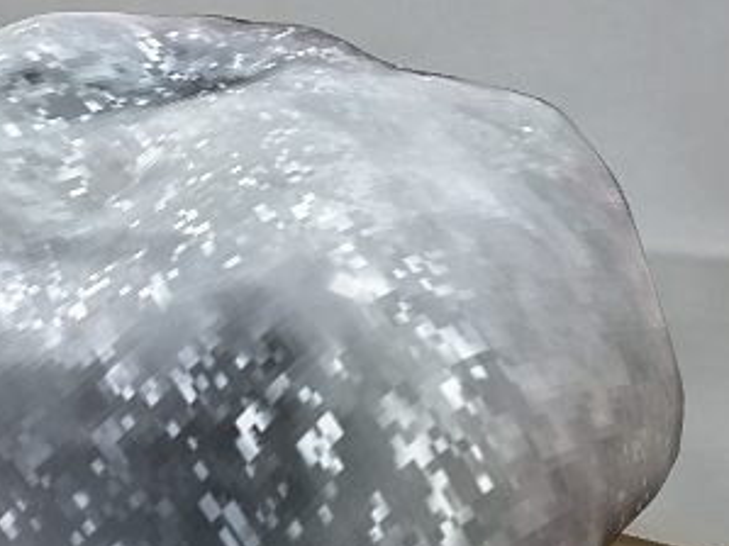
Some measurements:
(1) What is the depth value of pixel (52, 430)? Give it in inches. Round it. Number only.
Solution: 6
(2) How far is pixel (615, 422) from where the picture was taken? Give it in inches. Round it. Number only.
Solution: 8
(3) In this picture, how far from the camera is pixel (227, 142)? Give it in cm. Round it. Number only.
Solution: 20
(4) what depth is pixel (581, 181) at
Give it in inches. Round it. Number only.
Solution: 8
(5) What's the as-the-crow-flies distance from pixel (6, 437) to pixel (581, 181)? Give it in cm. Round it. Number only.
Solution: 9
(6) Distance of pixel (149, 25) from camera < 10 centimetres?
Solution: no
